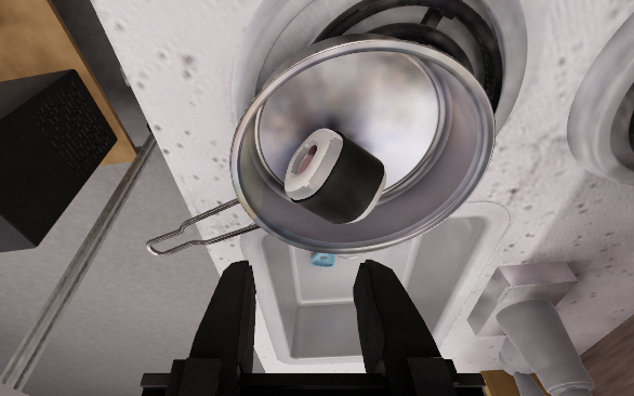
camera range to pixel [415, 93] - 12.9 cm
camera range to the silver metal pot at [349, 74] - 12.1 cm
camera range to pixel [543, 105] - 16.4 cm
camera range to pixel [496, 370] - 43.1 cm
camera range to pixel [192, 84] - 13.6 cm
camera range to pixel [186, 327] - 160.7 cm
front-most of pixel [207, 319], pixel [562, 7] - pixel [207, 319]
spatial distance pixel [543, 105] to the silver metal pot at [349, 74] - 10.8 cm
